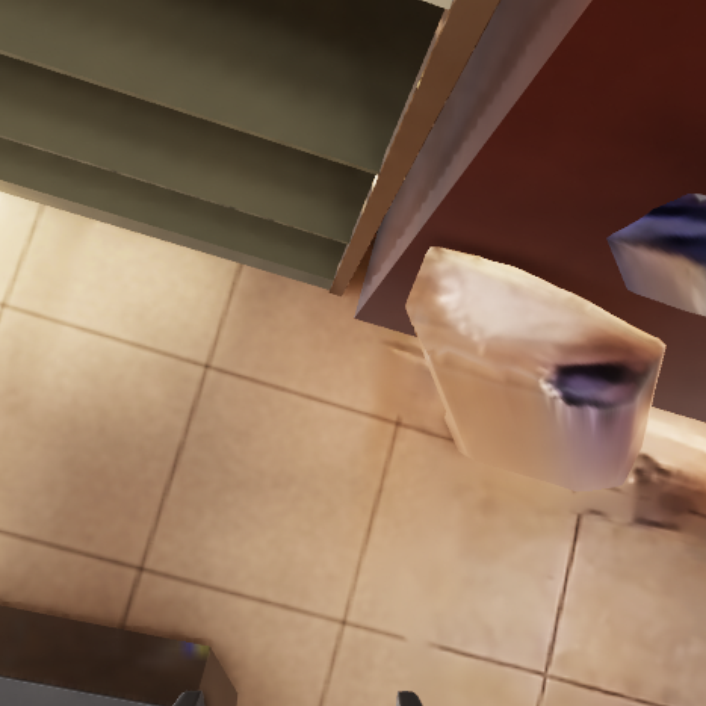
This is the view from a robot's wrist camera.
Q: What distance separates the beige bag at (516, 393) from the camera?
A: Along the camera's viewing axis, the beige bag at (516, 393) is 21.9 in out.
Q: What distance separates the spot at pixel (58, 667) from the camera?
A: Along the camera's viewing axis, the spot at pixel (58, 667) is 27.3 in out.
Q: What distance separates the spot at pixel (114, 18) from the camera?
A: Along the camera's viewing axis, the spot at pixel (114, 18) is 21.2 in out.
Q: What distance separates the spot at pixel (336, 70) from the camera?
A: Along the camera's viewing axis, the spot at pixel (336, 70) is 22.2 in out.
